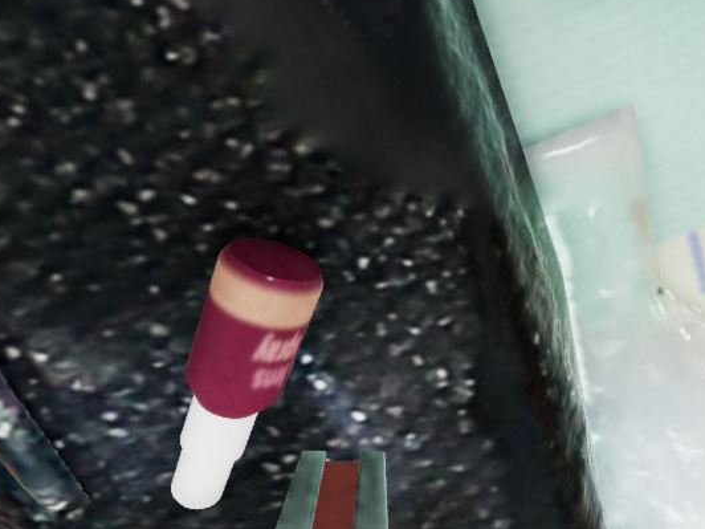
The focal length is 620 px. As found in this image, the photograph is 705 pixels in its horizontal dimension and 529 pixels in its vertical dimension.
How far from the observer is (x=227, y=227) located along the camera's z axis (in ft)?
0.64

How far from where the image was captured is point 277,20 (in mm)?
175

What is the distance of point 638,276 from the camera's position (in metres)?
0.24

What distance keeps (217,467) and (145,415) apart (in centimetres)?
3.6

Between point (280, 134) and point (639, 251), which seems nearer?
point (280, 134)

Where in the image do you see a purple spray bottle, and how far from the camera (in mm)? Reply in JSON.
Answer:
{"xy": [272, 322], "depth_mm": 171}

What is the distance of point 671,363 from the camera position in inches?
9.98

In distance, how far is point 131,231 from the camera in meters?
0.20

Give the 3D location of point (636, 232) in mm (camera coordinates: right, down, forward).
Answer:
(114, -13, 238)

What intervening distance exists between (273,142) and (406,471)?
0.12m

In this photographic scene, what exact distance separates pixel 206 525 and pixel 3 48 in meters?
0.17

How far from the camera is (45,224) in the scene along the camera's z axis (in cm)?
19.5

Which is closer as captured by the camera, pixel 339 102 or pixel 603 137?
pixel 339 102

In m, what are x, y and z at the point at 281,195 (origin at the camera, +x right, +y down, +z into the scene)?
(-0.021, -0.021, 0.191)

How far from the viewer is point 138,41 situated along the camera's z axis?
178 millimetres

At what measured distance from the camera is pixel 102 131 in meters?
0.19

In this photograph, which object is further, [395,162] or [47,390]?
[47,390]

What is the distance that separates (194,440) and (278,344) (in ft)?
0.14
